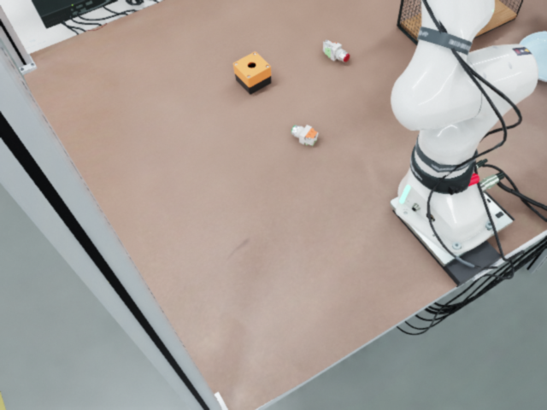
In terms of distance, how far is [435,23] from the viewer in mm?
855

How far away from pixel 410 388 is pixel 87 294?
116.9cm

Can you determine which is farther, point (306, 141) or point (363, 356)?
point (363, 356)

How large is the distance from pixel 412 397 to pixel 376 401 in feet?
0.38

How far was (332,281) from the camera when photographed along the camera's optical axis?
3.793 feet

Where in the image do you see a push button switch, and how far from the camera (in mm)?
[340, 55], 1474 mm

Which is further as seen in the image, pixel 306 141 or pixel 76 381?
pixel 76 381

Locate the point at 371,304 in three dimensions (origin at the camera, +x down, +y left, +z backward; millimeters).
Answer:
(205, -201, -1124)

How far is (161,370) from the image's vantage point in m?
0.67

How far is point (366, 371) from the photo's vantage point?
178.5cm

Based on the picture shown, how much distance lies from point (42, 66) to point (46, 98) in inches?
5.24

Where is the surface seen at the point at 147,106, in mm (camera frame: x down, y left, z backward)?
(-262, 335, -1452)

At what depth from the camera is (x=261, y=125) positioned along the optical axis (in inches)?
54.98

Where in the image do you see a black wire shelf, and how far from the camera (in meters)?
(414,22), 1.545 meters

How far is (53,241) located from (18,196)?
57 mm

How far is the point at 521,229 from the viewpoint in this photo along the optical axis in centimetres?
119.8

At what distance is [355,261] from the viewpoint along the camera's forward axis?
1178mm

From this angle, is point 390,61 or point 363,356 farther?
point 363,356

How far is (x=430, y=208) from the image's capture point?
1.13 metres
